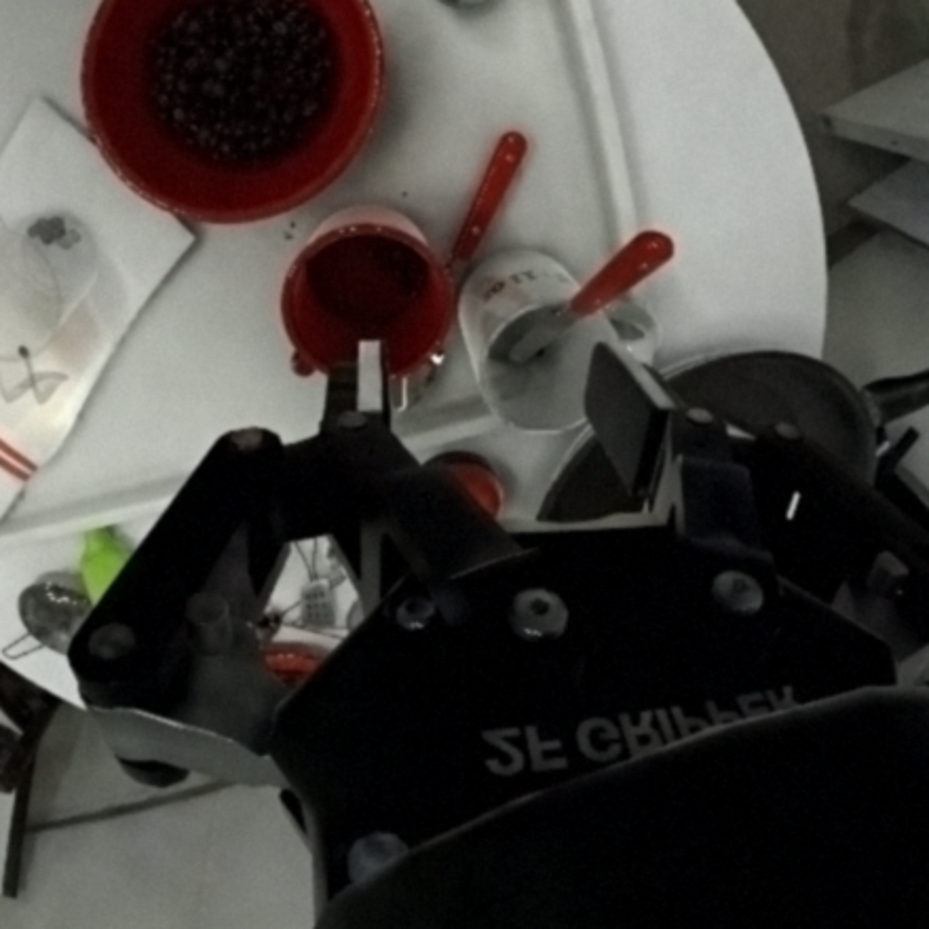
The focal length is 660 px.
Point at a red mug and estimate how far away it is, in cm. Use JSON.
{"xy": [330, 330], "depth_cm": 40.1}
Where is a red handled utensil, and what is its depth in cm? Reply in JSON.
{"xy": [659, 248], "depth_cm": 23.4}
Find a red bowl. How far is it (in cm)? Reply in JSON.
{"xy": [353, 41], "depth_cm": 32.4}
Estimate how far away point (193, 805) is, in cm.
100.2
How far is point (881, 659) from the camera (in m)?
0.066
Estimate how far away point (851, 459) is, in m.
0.462
